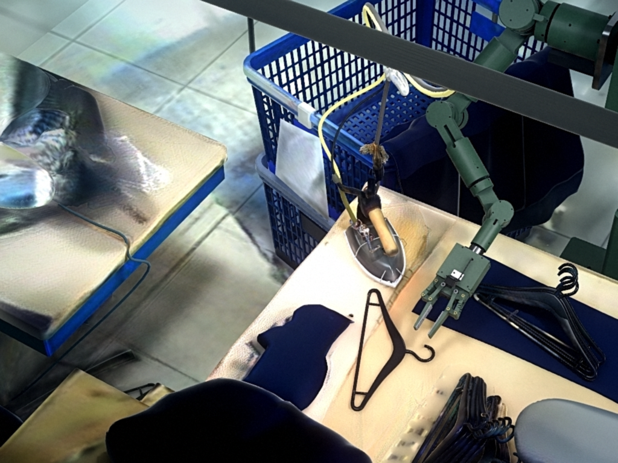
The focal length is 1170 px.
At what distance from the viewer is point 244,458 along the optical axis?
242.7 cm

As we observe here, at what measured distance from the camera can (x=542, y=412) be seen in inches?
97.66

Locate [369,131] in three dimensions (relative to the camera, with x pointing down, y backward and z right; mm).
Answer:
(-337, -3926, 204)

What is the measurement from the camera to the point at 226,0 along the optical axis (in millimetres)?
1721

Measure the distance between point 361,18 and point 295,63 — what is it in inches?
11.42

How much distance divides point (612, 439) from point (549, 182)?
1382mm

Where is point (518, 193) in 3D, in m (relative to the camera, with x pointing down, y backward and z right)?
(-0.118, -3.601, 0.644)

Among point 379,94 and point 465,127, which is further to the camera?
point 379,94

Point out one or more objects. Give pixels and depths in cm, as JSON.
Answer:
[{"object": "black plastic hanger", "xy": [388, 367], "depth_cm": 274.4}, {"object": "steam iron", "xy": [367, 243], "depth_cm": 291.2}]

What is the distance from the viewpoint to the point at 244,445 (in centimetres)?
245.9

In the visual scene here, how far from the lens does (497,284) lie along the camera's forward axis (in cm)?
292.5

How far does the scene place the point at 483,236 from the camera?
278.3 cm

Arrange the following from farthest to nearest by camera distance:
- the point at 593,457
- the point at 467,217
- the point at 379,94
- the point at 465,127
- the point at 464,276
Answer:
the point at 379,94 > the point at 467,217 > the point at 465,127 > the point at 464,276 > the point at 593,457

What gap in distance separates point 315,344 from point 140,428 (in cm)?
49.8

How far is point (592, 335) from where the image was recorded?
110.40 inches

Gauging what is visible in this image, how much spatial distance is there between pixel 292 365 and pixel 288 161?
95.8 cm

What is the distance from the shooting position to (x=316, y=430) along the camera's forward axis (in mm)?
2473

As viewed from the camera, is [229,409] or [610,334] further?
[610,334]
